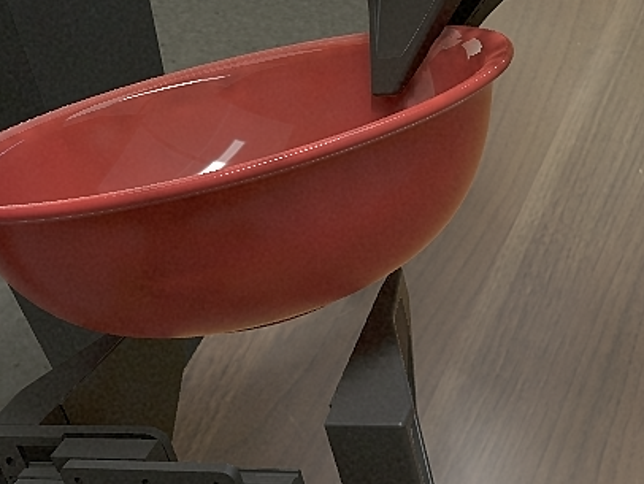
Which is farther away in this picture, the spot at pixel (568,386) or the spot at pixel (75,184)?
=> The spot at pixel (568,386) is deeper.
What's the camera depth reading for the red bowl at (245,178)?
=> 211 mm from the camera.
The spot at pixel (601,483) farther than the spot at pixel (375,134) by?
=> About 226 mm.
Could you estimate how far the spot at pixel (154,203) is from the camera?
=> Estimated at 217 mm.
